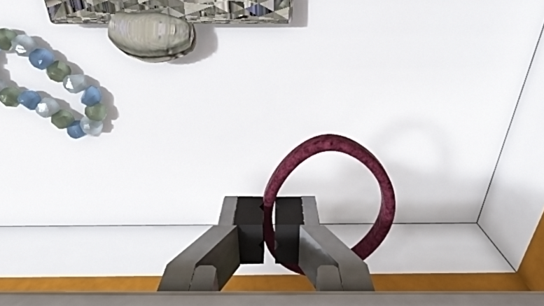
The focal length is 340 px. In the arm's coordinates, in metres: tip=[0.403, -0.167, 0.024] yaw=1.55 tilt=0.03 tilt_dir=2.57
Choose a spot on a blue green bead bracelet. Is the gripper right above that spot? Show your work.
Blue green bead bracelet: at (36, 55)
Where the gripper would land: (271, 128)
Gap right in the image ≈ -0.113 m
Gap up in the image ≈ 0.044 m
Image right, in the arm's axes = (cos(yaw), sin(yaw)) = (cos(1.55), sin(1.55)) = (0.021, 1.000)
Image up, in the arm's axes = (-sin(yaw), cos(yaw)) = (-1.000, 0.021)
Move = gap right * image right + gap up * image up = -0.113 * (0.021, 1.000) + 0.044 * (-1.000, 0.021) = (-0.046, -0.112) m
New position = tip + move = (0.403, -0.167) + (-0.046, -0.112) = (0.357, -0.279) m
Distance to move = sqrt((-0.046)^2 + (-0.112)^2) = 0.121 m
Lined up (within 0.02 m)? 0.121 >= 0.02, so no
